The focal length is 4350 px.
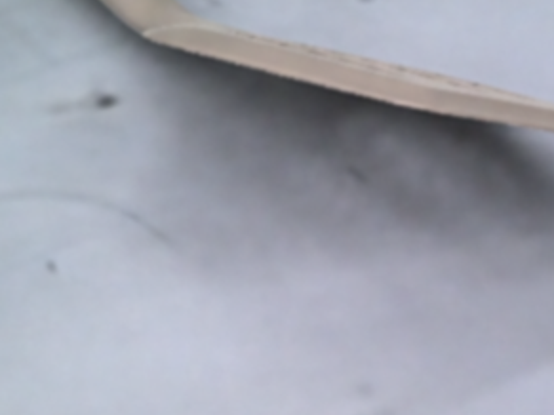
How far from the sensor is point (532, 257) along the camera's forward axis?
2.695 feet

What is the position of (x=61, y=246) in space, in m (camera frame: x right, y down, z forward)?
(-0.041, 0.007, 0.827)

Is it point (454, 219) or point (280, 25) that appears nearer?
point (454, 219)

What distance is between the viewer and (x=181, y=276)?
81.8 centimetres

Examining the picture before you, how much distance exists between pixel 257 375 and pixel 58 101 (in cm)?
10.2

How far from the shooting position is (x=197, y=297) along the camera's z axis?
31.98 inches

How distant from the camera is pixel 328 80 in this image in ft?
2.566

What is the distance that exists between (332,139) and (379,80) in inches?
3.00

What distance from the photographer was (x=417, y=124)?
2.823 ft

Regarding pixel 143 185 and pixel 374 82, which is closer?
pixel 374 82

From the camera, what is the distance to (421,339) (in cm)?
80.0

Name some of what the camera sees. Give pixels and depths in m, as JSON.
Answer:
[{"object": "slotted spatula", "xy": [160, 21], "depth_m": 0.868}]

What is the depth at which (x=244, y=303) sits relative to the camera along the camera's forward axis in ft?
2.659

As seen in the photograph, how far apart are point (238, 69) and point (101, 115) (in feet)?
0.104

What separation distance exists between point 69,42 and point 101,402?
4.89 inches

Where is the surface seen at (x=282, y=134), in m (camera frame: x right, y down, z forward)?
(0.001, -0.014, 0.859)

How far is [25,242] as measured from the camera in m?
0.829
